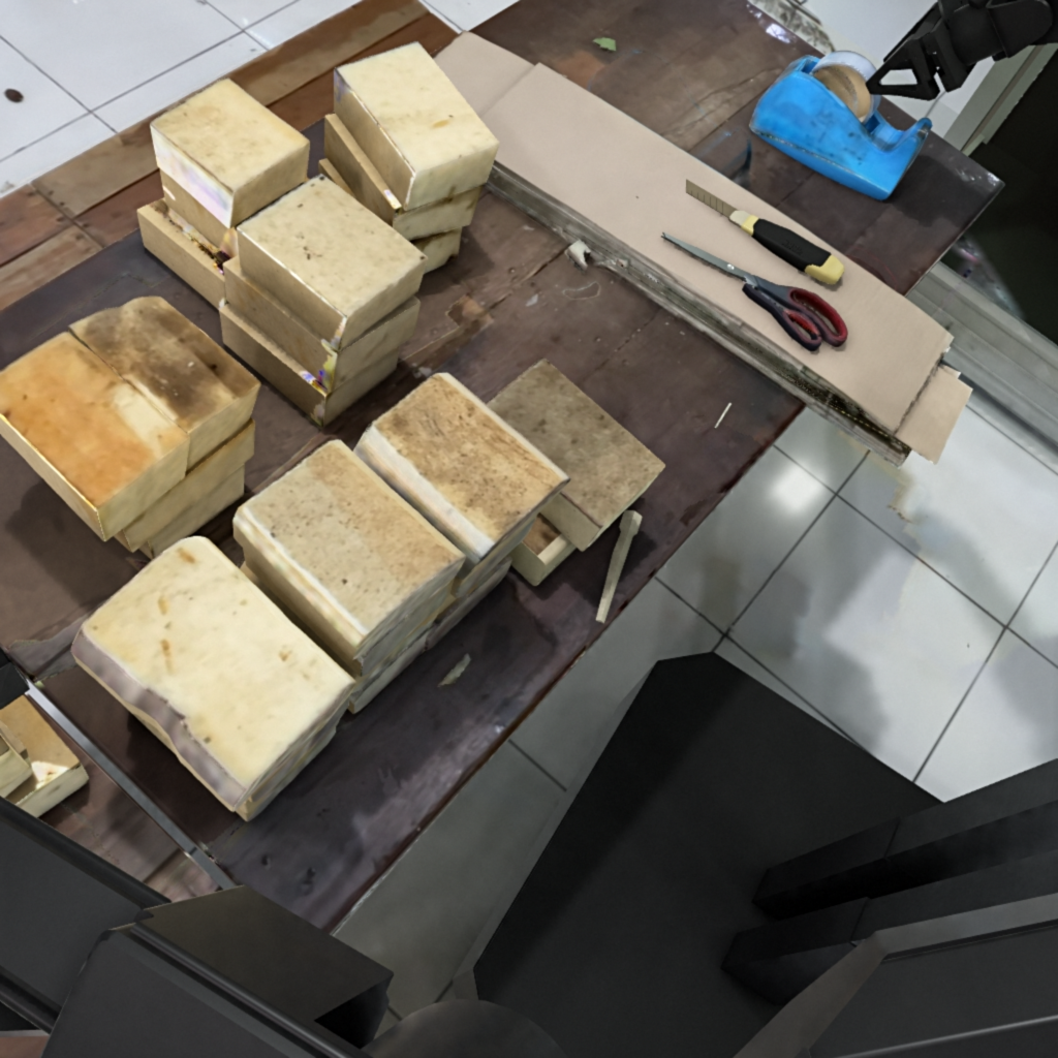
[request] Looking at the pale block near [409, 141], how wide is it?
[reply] 106 millimeters
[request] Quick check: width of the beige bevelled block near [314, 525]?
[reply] 128 millimeters
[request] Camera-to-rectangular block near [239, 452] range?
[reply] 829 millimeters
